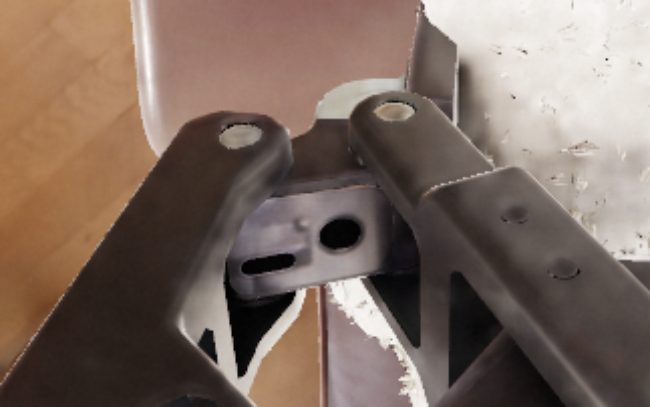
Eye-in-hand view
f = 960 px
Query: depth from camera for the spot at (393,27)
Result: 22.9 centimetres
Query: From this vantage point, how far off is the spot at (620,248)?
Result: 12.2 centimetres
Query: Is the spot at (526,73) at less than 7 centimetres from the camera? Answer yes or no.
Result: no
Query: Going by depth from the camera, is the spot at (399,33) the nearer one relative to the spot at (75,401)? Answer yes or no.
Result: no
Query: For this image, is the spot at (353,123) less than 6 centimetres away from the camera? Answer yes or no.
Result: no
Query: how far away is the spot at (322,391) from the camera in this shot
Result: 48.9 centimetres
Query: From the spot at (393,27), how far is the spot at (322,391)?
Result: 29.3 centimetres
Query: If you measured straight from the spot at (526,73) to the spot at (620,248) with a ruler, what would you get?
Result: 2.6 centimetres
